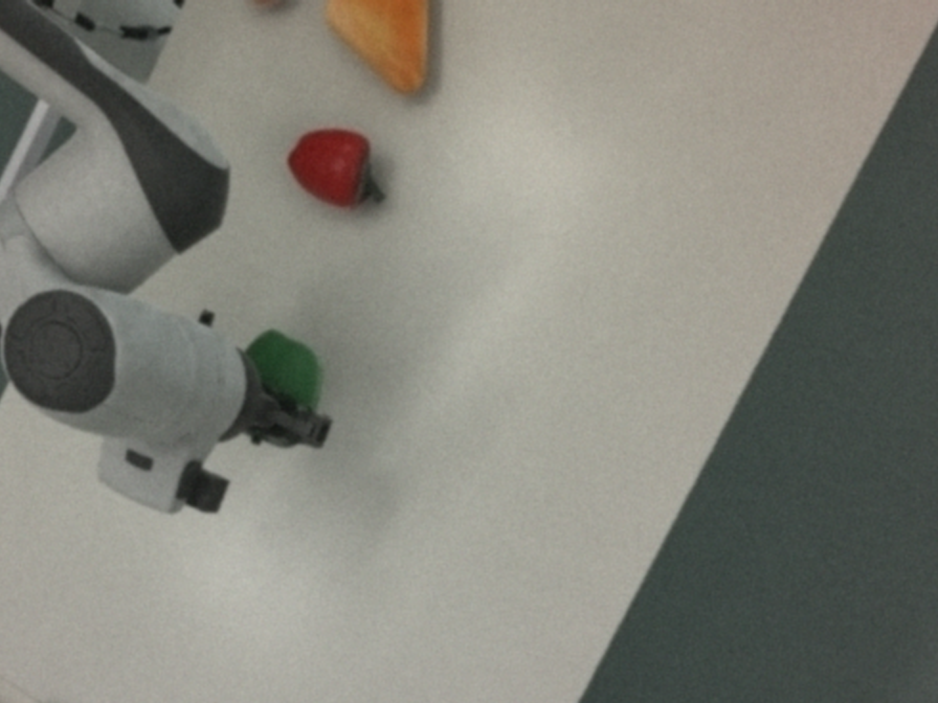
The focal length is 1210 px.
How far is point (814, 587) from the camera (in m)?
1.711
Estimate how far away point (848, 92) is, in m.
0.939
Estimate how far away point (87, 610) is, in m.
1.116
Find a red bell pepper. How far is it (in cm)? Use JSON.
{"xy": [343, 158], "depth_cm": 99.7}
